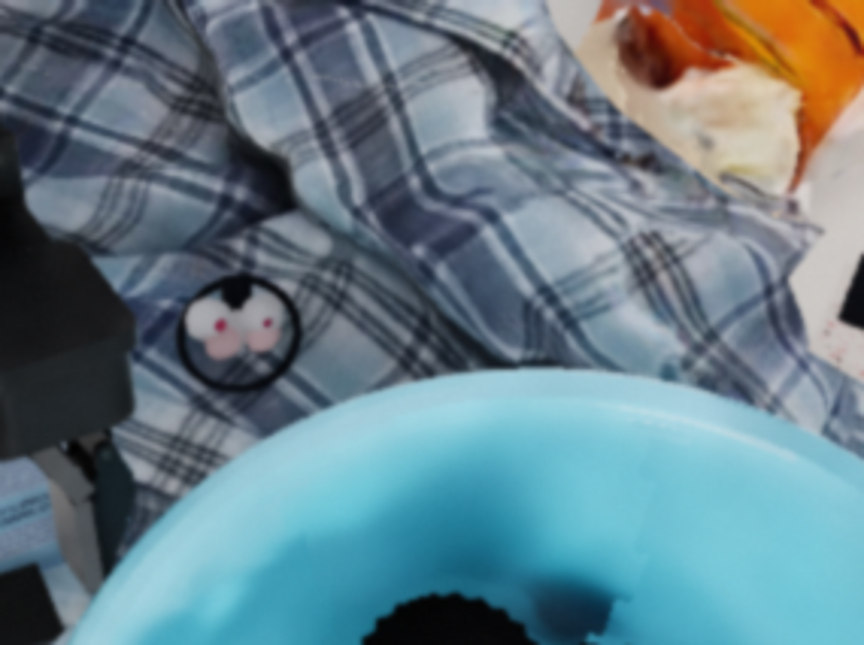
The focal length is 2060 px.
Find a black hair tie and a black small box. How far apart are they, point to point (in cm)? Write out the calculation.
Black hair tie: at (265, 322), depth ≈ 77.0 cm
Black small box: at (13, 604), depth ≈ 69.4 cm
Gap across the image ≈ 13.3 cm
Depth gap = 77.0 - 69.4 = 7.6 cm
Total distance = √(gap across the image² + depth gap²) = √(13.3² + 7.6²) = 15.3 cm
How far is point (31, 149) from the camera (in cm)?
79.6
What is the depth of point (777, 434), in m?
0.63
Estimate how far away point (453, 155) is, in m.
0.69
